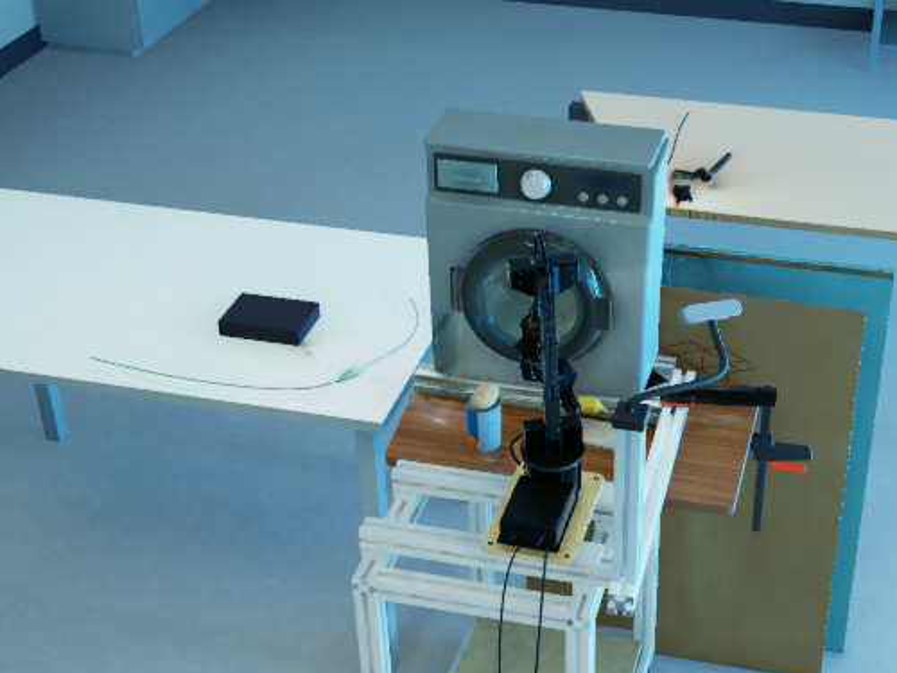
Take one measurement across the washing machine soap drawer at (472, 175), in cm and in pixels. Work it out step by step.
Physical size ≈ 10.1 cm
Edge pixels: (438, 172), (496, 178)
Apparent size = √((496 - 438)² + (178 - 172)²) = 58 px
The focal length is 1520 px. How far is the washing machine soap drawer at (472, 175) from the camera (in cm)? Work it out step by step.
Depth = focal length × physical size / apparent size = 1520 × 10.1 / 58 = 264.7 cm
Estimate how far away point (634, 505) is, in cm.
216.9
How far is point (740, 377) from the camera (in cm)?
281.4
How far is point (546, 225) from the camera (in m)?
2.514
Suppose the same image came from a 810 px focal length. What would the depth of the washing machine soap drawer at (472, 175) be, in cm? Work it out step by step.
Depth = focal length × physical size / apparent size = 810 × 10.1 / 58 = 141.1 cm
